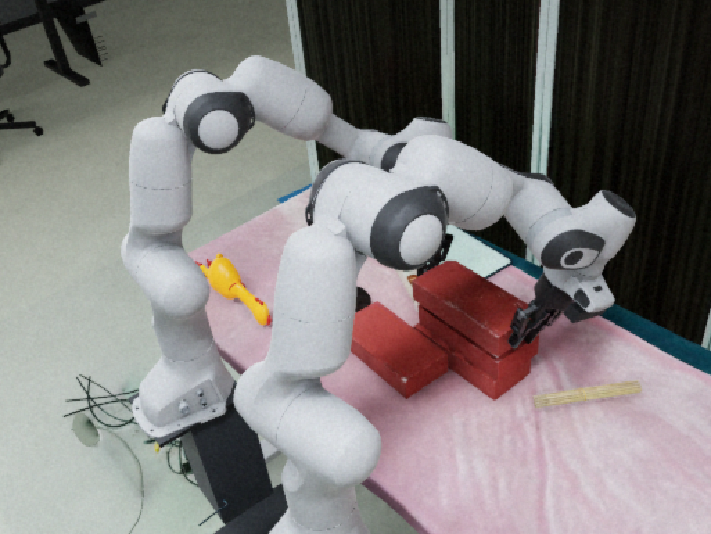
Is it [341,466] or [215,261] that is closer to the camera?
[341,466]

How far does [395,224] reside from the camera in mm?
901

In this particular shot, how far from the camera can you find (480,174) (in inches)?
39.94

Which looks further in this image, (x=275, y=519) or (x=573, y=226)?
(x=275, y=519)

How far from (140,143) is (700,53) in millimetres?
1146

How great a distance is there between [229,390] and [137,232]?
429mm

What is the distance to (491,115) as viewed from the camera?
2.148 metres

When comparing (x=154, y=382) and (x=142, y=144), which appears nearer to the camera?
(x=142, y=144)

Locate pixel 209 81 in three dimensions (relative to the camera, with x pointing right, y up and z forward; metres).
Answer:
(-0.249, 0.318, 1.263)

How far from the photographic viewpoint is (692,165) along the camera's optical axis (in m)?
1.710

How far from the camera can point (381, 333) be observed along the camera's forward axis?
163.1 centimetres

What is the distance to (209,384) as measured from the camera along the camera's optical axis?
1.535 meters

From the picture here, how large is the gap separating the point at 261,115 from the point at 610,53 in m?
0.864

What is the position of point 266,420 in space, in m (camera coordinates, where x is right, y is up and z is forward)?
(-0.127, -0.219, 1.057)

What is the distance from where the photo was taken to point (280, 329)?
98.1 cm

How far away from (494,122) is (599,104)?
15.99 inches

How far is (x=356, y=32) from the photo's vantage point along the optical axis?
2334mm

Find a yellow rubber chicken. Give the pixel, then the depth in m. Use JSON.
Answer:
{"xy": [233, 286], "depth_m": 1.828}

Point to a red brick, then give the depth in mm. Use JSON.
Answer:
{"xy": [398, 343], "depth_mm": 1601}
